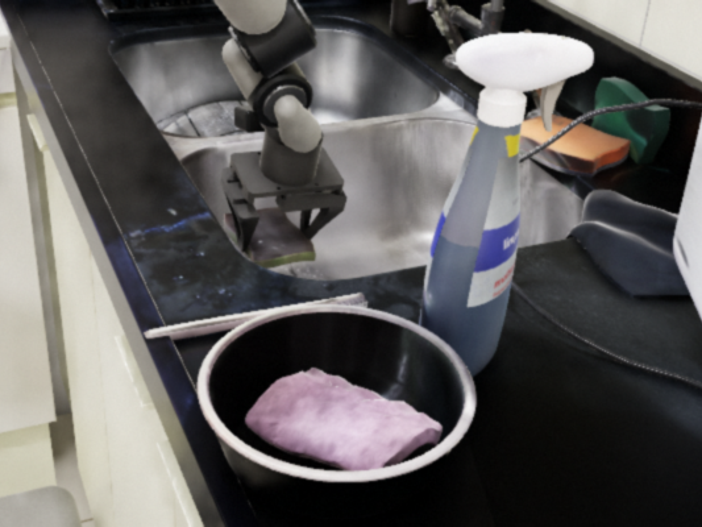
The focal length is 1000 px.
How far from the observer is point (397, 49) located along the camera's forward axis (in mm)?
1420

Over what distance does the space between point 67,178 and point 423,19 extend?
24.46 inches

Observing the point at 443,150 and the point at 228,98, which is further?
the point at 228,98

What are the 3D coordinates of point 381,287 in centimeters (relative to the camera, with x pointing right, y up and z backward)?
(2.6, -2.1, -86.3)

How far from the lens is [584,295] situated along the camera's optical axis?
871mm

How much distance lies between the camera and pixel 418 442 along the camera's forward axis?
0.62m

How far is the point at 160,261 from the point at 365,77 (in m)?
0.73

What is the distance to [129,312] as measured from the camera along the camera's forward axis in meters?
0.81

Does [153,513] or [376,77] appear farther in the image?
[376,77]

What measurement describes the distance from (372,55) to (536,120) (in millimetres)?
421

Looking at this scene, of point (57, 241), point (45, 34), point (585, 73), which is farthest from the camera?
point (57, 241)

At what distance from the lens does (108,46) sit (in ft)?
4.40

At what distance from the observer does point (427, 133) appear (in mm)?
1251

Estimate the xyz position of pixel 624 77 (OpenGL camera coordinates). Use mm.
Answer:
(313, 213, -1144)

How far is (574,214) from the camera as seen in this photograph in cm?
109.3

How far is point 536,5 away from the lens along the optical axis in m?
1.28

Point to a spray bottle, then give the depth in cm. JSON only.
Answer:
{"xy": [468, 320], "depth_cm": 72.0}

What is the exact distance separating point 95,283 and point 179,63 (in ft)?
1.45
